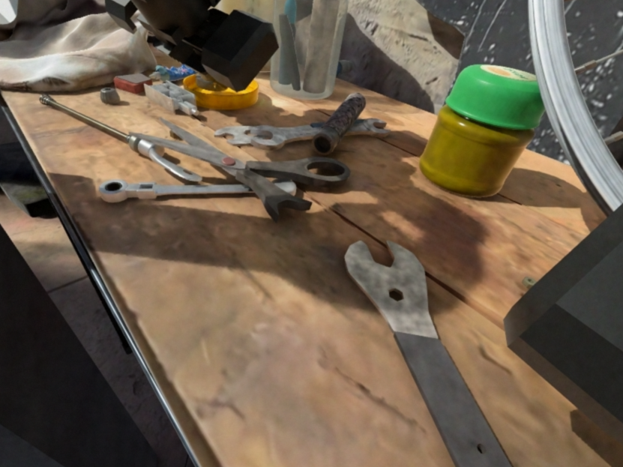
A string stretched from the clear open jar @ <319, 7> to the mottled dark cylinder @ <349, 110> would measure 13.2 centimeters.
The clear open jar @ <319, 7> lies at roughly 33.1 centimeters from the camera.
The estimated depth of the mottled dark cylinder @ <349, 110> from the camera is 31.0 centimeters.
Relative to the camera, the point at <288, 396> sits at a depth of 13.3 centimeters.
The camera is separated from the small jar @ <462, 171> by 25.7 centimeters.
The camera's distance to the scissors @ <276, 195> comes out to 20.9 centimeters.
